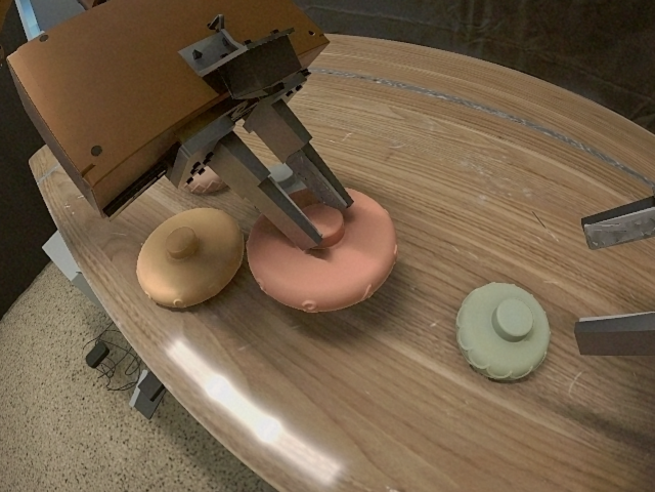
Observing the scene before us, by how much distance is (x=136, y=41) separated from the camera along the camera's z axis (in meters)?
0.100

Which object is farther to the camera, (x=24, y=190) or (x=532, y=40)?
(x=24, y=190)

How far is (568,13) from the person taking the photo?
34.1 centimetres

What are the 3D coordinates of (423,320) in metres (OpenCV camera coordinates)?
(0.062, 0.048, 0.194)

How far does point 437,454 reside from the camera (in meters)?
0.140

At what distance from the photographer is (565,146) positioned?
31.5 cm

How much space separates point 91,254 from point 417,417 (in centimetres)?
31.6

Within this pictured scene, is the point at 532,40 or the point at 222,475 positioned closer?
the point at 532,40

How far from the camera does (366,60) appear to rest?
20.19 inches

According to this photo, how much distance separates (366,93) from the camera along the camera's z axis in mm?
411

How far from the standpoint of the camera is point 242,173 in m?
0.136

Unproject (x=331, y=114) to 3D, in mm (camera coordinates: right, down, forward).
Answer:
(5, -166, 375)

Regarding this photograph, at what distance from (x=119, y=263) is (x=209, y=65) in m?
0.212

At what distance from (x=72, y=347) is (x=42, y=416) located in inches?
15.08

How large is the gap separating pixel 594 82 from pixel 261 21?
644mm

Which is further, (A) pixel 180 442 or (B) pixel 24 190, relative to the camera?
(B) pixel 24 190

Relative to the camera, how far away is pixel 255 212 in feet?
0.883
